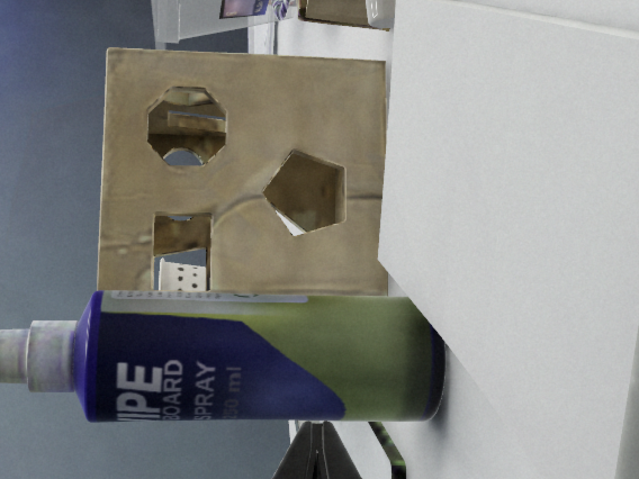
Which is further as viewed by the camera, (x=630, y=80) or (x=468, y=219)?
(x=468, y=219)

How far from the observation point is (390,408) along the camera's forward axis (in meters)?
0.38

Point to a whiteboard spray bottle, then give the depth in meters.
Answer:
[388, 339], 0.376 meters

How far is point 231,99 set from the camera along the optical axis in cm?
48.8

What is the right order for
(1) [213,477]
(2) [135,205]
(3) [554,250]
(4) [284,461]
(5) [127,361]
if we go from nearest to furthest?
(4) [284,461] → (3) [554,250] → (5) [127,361] → (2) [135,205] → (1) [213,477]

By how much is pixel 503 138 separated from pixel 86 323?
17.2cm

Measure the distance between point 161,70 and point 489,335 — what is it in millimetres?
253

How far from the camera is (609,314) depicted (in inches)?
8.61

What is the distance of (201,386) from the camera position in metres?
0.36

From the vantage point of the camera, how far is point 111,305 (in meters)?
0.37

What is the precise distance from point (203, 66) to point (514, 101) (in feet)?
0.79

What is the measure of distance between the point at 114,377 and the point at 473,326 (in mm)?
134

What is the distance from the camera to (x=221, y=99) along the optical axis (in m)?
0.49

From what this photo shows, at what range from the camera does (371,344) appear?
37.5cm

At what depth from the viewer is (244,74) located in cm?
49.1

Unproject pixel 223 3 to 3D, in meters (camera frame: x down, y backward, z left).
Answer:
(-0.194, -0.809, 0.079)

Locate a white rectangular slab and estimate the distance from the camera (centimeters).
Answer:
(502, 231), 29.0 centimeters

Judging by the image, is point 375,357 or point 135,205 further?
point 135,205

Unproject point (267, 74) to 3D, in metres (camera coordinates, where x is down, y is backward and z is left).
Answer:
(-0.083, -0.492, 0.026)
